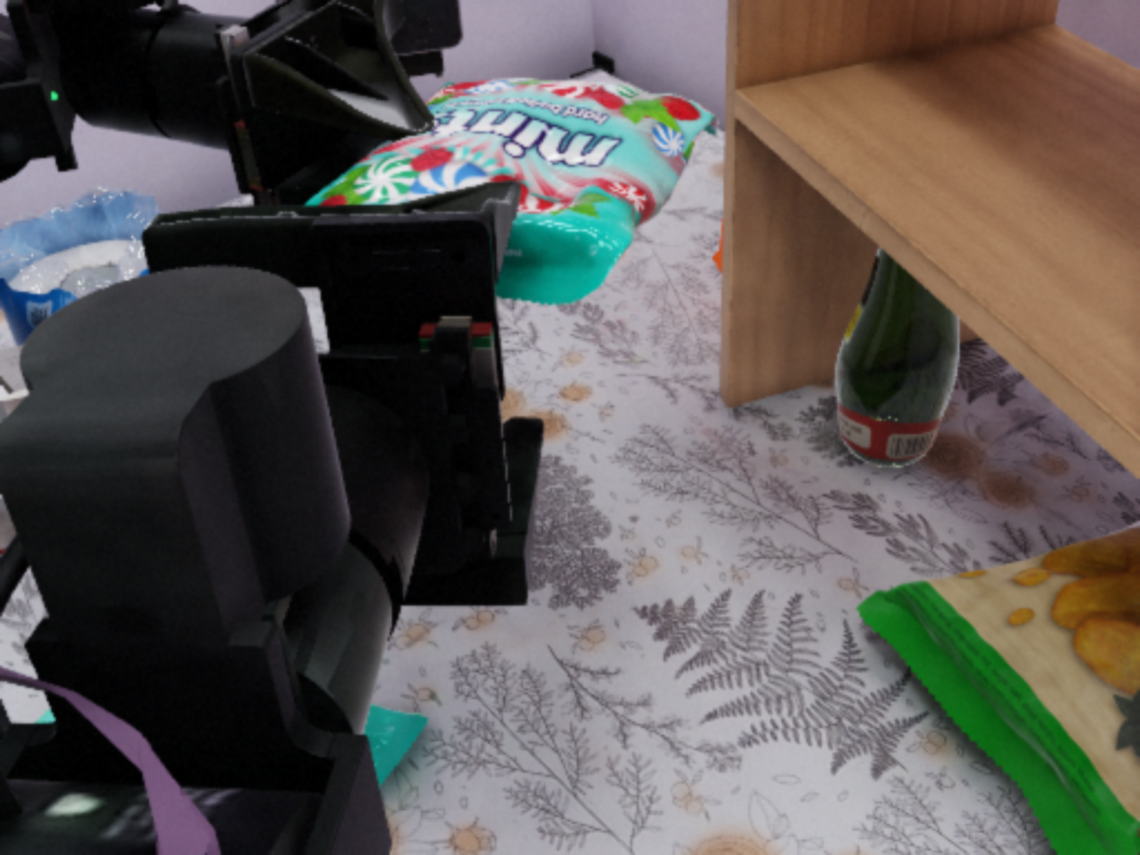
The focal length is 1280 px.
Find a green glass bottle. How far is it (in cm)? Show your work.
Pixel: (900, 315)
Endpoints: (841, 343), (955, 384)
Apparent size = √((955 - 841)² + (384 - 343)²) = 121 px
Actual size ≈ 6.8 cm
Depth = focal length · actual size / apparent size = 1280 · 6.8 / 121 = 71.9 cm
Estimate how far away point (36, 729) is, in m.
0.273
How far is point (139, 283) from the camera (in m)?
0.276
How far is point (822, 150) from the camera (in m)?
0.622
